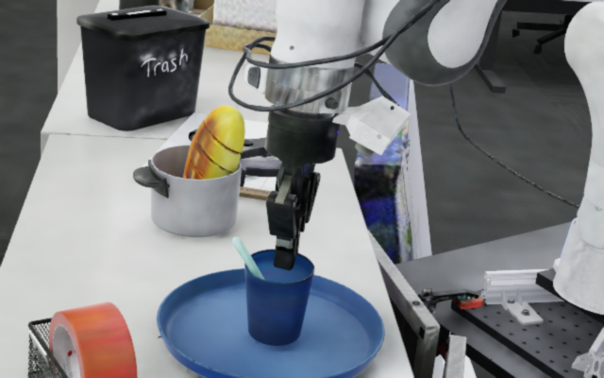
The estimated depth of the light grey pot seen at (172,214) from the camera is 1.41 m.
The blue cup seen at (282,300) sits 1.14 m from the camera.
Out of the black wire mesh holder seen at (42,361) and the bin lid seen at (162,23), closest to the camera is the black wire mesh holder.
